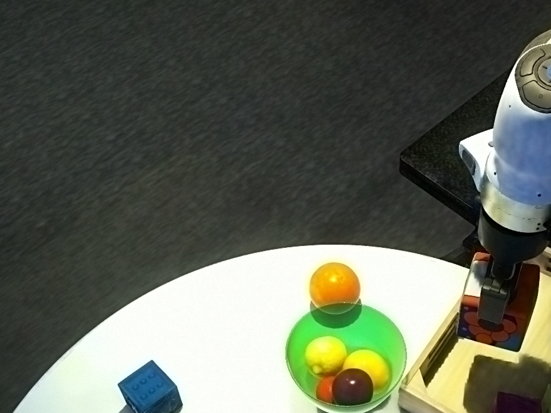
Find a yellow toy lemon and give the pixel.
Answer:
(324, 356)

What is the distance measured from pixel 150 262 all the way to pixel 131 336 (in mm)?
1412

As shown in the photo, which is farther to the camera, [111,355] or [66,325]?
[66,325]

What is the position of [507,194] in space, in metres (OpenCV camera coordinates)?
(0.220, -0.011, 0.807)

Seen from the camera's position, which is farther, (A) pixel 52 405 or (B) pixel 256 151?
(B) pixel 256 151

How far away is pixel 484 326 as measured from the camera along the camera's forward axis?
98.4 cm

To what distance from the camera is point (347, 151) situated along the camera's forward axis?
9.287 ft

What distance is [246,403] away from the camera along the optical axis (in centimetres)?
112.4

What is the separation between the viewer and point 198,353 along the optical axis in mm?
1178

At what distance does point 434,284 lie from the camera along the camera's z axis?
1218 millimetres

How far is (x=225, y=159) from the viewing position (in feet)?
9.337

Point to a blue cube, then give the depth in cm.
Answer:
(142, 398), 108.2 cm

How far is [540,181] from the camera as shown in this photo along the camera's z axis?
77.9cm

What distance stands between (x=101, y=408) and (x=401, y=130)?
75.85 inches

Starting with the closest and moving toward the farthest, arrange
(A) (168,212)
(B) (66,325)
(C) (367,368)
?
1. (C) (367,368)
2. (B) (66,325)
3. (A) (168,212)

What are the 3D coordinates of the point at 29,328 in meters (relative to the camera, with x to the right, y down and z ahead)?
(-0.702, 0.348, 2.489)

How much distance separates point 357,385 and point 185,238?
1.669m

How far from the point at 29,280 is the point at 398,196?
1.148 m

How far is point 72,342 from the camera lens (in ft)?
8.030
